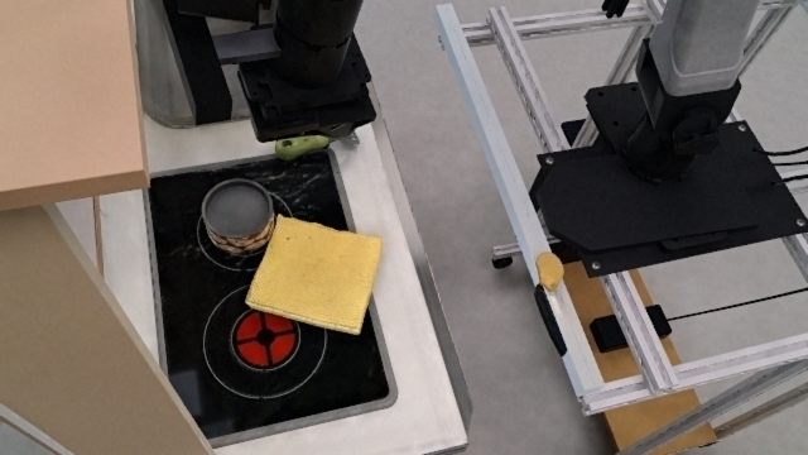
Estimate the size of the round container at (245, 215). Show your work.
Physical size: about 7.1 cm
Edge pixels: (237, 178), (237, 254)
Size in the image = 254 - 178 = 76 px
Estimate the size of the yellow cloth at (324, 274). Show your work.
Physical size: about 10.5 cm
Edge pixels: (262, 259), (372, 287)
Size in the image = sqrt((372 - 262)^2 + (287 - 259)^2) = 114 px
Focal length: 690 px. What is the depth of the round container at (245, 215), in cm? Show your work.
Depth = focal length * physical size / size in the image = 690 * 7.1 / 76 = 64.5 cm
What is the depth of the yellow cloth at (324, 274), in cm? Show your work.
Depth = focal length * physical size / size in the image = 690 * 10.5 / 114 = 63.6 cm
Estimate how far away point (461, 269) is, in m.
1.434
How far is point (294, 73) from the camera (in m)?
0.513
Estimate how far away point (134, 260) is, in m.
0.635
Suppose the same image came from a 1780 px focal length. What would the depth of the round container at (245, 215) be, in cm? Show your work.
Depth = focal length * physical size / size in the image = 1780 * 7.1 / 76 = 166.3 cm
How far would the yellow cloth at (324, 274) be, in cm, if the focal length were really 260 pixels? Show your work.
Depth = focal length * physical size / size in the image = 260 * 10.5 / 114 = 23.9 cm
